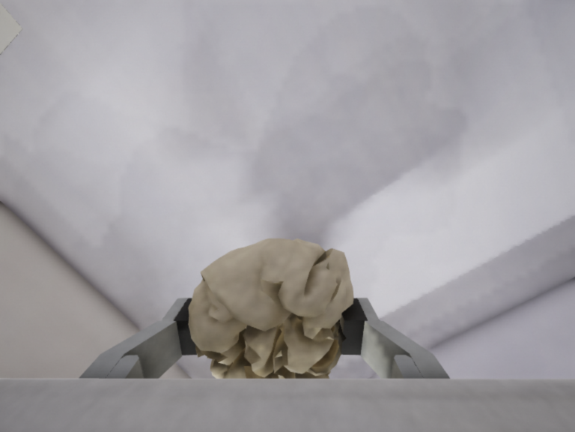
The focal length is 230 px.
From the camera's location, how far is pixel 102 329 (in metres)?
0.166

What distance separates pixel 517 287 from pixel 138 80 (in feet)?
0.978

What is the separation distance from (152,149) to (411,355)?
0.171m

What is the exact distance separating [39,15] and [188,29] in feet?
0.270

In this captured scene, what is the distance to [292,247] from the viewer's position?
89 mm

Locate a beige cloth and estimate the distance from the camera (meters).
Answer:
(255,323), 0.081 meters

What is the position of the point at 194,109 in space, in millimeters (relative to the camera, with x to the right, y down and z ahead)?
(-57, -65, 141)

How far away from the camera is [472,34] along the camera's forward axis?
12.8cm

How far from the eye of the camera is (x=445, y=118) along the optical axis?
14.1 centimetres

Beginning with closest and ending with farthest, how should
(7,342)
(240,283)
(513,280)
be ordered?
1. (240,283)
2. (7,342)
3. (513,280)

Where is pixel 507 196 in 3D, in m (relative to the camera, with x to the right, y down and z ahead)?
(0.147, -0.013, 0.154)

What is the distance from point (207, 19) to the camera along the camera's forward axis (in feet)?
0.417

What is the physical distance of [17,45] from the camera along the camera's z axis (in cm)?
13.2

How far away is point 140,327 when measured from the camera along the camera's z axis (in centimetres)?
18.8

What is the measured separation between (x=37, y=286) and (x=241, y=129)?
0.166 m

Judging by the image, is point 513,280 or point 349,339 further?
point 513,280

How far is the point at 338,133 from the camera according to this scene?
0.144 metres
